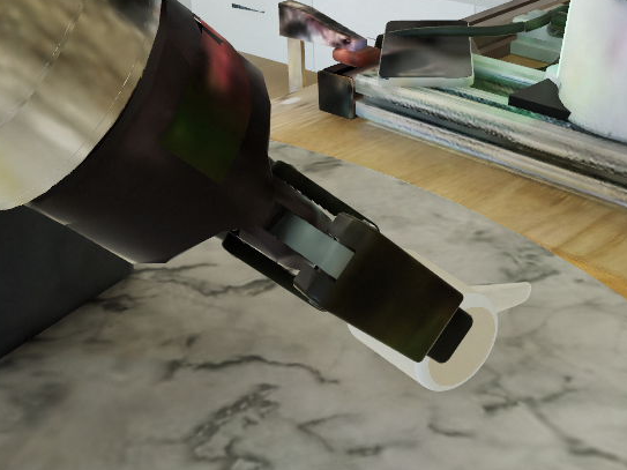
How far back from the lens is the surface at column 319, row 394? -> Depth: 39.7 cm.
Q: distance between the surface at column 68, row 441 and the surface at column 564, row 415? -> Roughly 20.0 cm.
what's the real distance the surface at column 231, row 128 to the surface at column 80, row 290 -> Looks like 22.0 cm.
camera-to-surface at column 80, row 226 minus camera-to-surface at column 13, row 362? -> Around -15.0 cm, I think.
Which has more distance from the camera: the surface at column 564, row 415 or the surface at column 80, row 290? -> Probably the surface at column 80, row 290.
